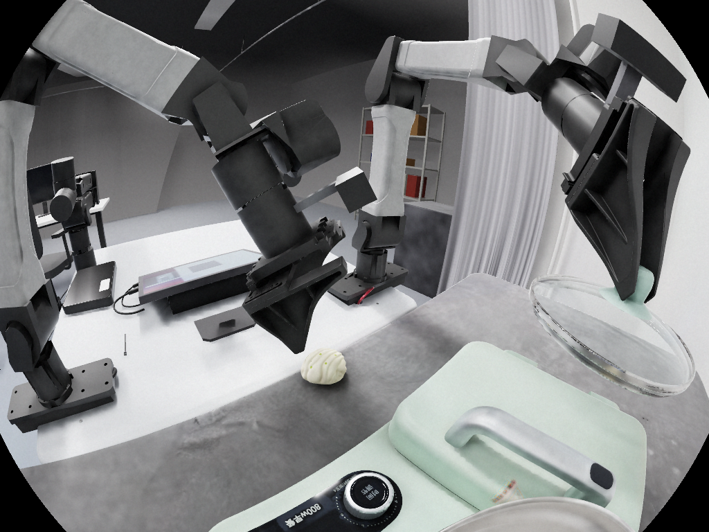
What's the distance from my viewpoint to the cream swirled bun located at x=329, y=361? Measure in inches.
12.4 inches
In this photo, does the small monitor located at x=189, y=279 lie less than 6.8 inches from the point the shot was taken from?
no
the depth at the glass pot lid located at x=582, y=318? Measure in inches.
4.5 inches
ok so the point at x=289, y=185 and the point at x=381, y=64, which one is further away from the camera in this shot
the point at x=289, y=185
Need depth of the flat black box located at x=83, y=292 from the camera. Measure in inches.
13.9 inches
Depth ordering question: the point at x=403, y=336 in front of the point at x=267, y=476 relative to the camera?
no
Is the point at x=421, y=206 nearer than 100 inches to the camera or not?
yes
